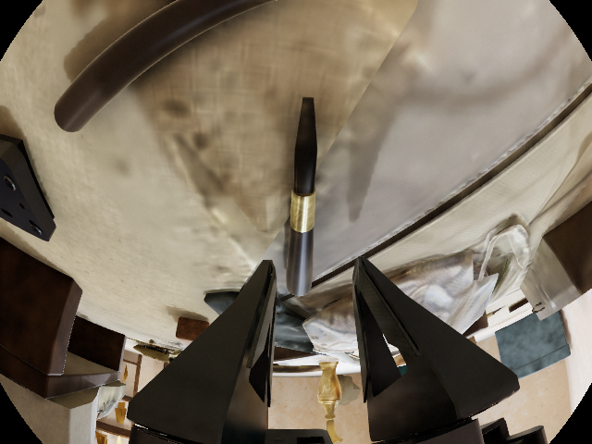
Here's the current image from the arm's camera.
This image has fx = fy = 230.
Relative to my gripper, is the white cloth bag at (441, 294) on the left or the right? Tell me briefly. Relative to the end effector, the white cloth bag at (441, 294) falls on the right.
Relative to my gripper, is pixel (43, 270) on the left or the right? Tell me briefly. Relative to the end effector, pixel (43, 270) falls on the left.
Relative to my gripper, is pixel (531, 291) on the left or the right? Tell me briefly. Relative to the end effector, pixel (531, 291) falls on the right.
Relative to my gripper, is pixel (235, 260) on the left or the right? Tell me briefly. Relative to the end effector, pixel (235, 260) falls on the left.
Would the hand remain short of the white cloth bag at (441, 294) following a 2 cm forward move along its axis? No.
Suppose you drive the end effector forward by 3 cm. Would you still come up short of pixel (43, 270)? No.
